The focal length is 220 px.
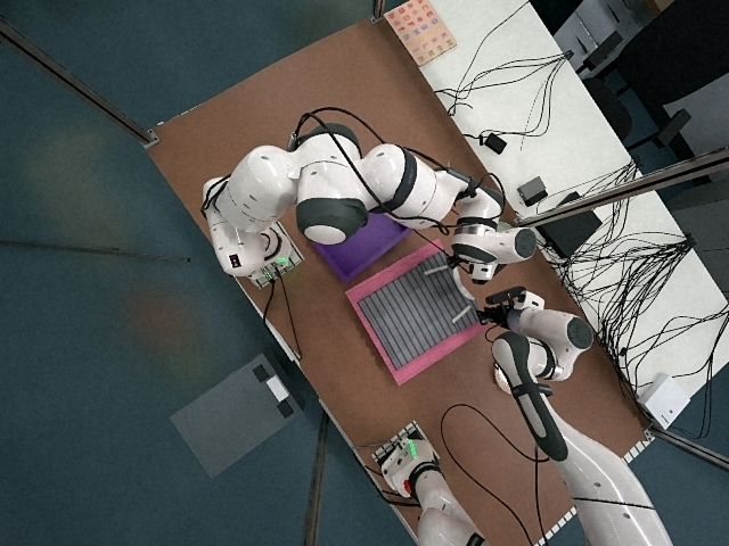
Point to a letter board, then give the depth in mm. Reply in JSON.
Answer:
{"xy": [415, 23], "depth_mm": 1032}

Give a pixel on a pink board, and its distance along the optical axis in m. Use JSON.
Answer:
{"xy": [407, 264], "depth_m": 0.881}

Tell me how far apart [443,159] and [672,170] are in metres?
0.673

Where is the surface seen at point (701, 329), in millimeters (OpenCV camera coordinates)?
(1712, 287, 1109)

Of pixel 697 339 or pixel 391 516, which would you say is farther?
pixel 391 516

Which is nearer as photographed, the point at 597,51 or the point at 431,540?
the point at 431,540

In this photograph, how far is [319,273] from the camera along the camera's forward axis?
92.9 cm

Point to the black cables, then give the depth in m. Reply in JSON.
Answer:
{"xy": [669, 246], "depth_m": 1.105}

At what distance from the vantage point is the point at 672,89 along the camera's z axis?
1253 mm

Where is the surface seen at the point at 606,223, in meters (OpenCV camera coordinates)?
(1.200, -0.246, 1.081)

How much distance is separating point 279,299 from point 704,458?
6.013 ft

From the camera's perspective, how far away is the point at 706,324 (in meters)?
1.114

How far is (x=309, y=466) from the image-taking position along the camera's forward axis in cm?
157.9

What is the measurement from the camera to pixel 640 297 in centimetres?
108.4

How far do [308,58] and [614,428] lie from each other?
221.4 centimetres

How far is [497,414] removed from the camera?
38.32 inches

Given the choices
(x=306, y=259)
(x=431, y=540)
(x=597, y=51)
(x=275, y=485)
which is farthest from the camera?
(x=275, y=485)

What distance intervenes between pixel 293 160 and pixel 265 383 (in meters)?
1.008

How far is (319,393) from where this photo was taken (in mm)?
902

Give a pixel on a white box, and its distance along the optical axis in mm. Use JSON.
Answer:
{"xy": [673, 399], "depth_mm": 1037}

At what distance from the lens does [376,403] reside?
92.4 centimetres
